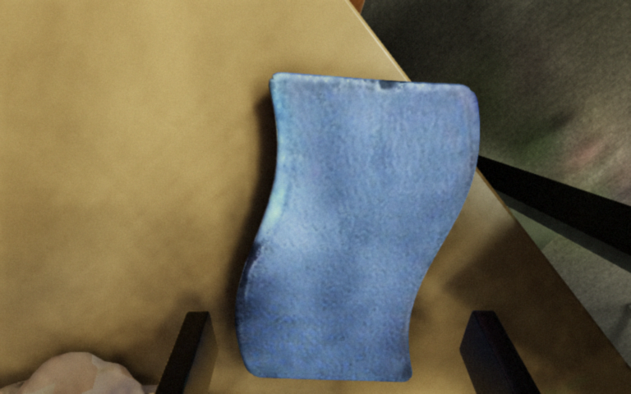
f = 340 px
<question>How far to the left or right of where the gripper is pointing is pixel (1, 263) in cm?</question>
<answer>Around 13.2 cm to the left.</answer>
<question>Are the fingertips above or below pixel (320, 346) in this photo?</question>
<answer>In the photo, the fingertips are above pixel (320, 346).</answer>
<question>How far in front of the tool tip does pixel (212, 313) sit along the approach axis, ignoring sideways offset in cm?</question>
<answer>Around 0.6 cm forward.</answer>
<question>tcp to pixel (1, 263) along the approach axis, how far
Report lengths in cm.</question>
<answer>About 1.2 cm.</answer>
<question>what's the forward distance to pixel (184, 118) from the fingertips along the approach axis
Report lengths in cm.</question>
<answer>Close to 2.8 cm.</answer>
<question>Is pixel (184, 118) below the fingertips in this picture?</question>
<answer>No.</answer>
